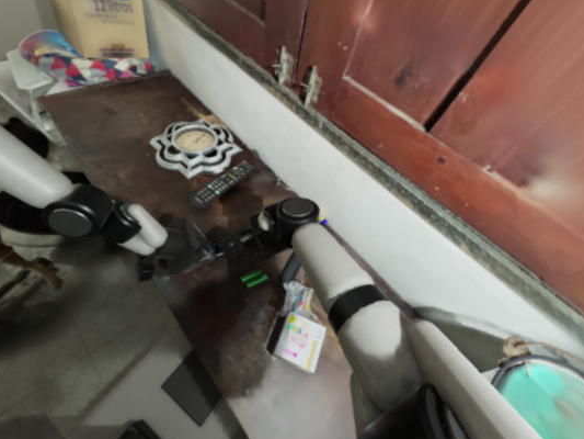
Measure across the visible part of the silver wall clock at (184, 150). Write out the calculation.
Actual size ≈ 23.7 cm
Endpoints: (156, 158), (233, 138)
Apparent size = √((233 − 156)² + (158 − 138)²) = 80 px
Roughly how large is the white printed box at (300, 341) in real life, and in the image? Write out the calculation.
Actual size ≈ 10.6 cm
Endpoints: (292, 364), (310, 318)
Apparent size = √((310 − 292)² + (364 − 318)²) = 49 px
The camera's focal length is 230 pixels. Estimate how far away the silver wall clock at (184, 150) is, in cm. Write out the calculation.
Depth = focal length × actual size / apparent size = 230 × 23.7 / 80 = 68.1 cm
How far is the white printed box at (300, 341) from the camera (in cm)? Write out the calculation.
Depth = focal length × actual size / apparent size = 230 × 10.6 / 49 = 49.8 cm
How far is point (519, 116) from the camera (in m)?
0.278
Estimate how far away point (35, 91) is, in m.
1.165
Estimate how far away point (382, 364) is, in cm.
17.8
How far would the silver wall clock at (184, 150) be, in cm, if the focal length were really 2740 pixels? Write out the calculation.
Depth = focal length × actual size / apparent size = 2740 × 23.7 / 80 = 811.7 cm
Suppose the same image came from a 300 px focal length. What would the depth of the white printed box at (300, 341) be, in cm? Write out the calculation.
Depth = focal length × actual size / apparent size = 300 × 10.6 / 49 = 64.9 cm
